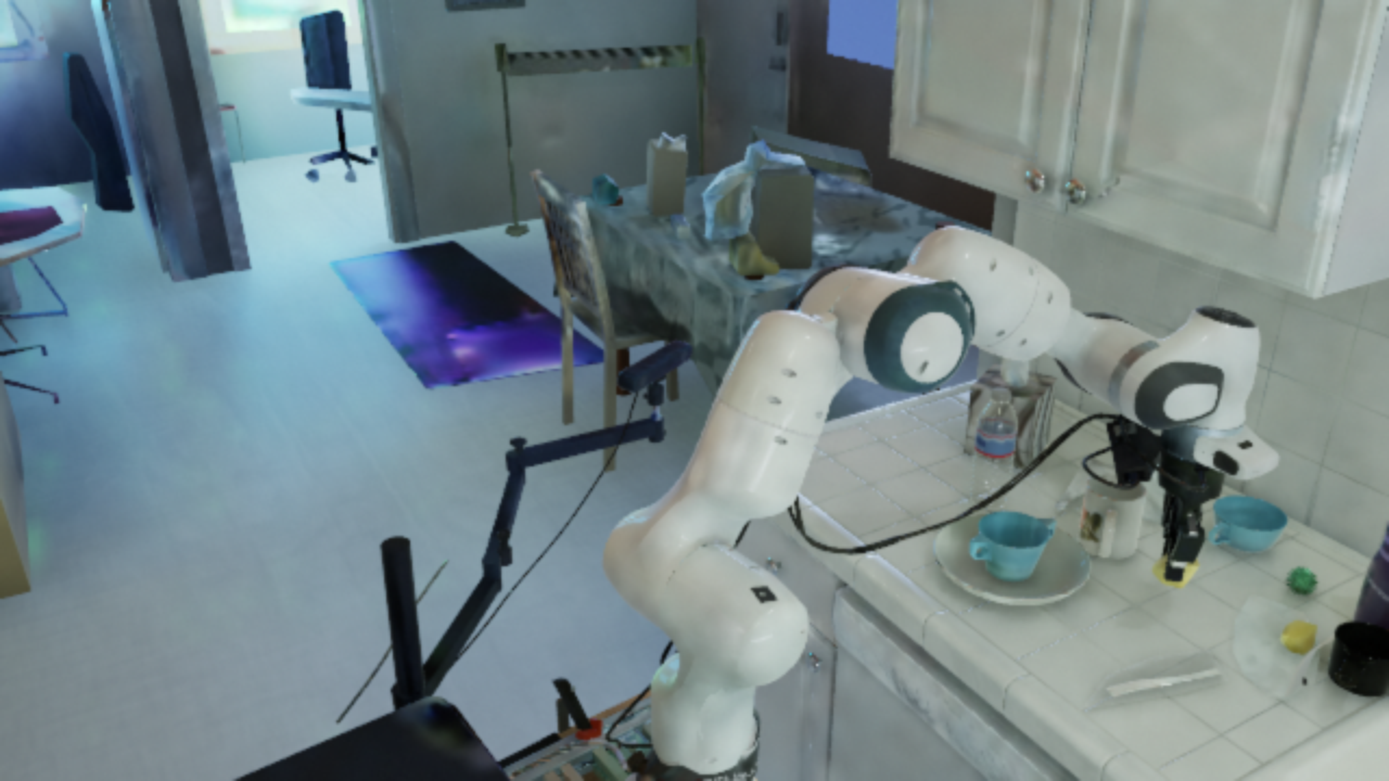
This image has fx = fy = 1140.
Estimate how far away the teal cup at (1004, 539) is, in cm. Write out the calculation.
True size ~ 9.4 cm
Endpoints: (978, 528), (1039, 555)
Apparent size = sqrt((1039 - 978)**2 + (555 - 528)**2) = 67 px
Depth = focal length * true size / apparent size = 1140 * 9.4 / 67 = 159.9 cm
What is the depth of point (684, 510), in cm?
112.8
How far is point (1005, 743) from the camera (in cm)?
144.0
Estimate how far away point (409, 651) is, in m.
1.314
